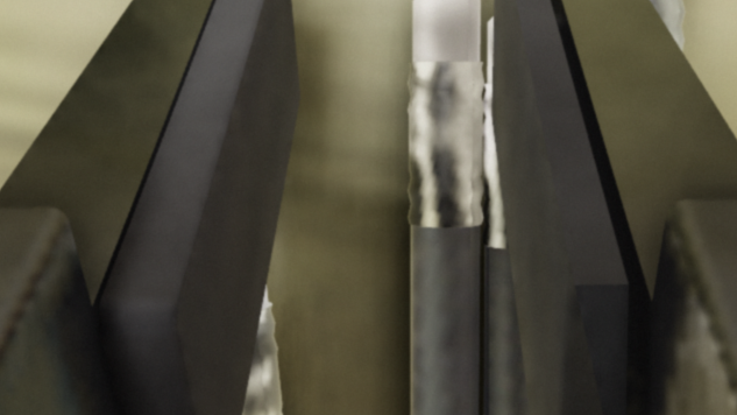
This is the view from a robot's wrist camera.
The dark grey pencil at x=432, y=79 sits 9.6cm from the camera.
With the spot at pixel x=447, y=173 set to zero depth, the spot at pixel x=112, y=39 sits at -4.0cm.
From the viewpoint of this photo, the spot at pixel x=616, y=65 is 5.2cm away.
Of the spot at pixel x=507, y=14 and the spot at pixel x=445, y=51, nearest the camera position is the spot at pixel x=507, y=14.
